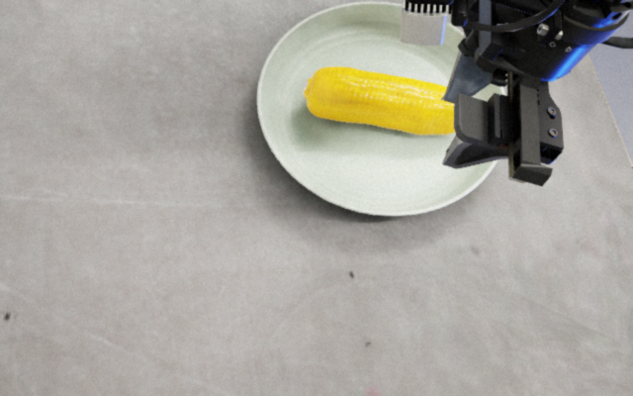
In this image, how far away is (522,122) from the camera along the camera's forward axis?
0.387 m

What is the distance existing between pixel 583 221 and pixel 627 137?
104.3 cm

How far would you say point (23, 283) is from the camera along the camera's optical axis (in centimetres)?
53.2

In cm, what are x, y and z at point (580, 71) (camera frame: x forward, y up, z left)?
(64.9, 10.8, -22.5)

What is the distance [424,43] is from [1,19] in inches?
16.43

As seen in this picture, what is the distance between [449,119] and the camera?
0.582m

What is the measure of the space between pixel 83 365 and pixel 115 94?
8.52 inches

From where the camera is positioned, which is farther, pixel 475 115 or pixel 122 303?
pixel 122 303

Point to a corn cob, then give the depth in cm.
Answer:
(339, 89), 57.0 cm

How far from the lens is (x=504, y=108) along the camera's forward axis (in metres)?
0.404

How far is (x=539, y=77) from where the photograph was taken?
0.399m

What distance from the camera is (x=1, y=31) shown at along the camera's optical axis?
0.624 metres

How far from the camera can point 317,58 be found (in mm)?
629

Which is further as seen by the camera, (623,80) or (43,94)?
(623,80)

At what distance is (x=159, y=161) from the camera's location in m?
0.582

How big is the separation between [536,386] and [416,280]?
0.109 meters

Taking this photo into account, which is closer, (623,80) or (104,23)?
(104,23)

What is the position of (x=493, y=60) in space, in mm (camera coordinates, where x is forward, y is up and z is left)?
(394, 71, -91)
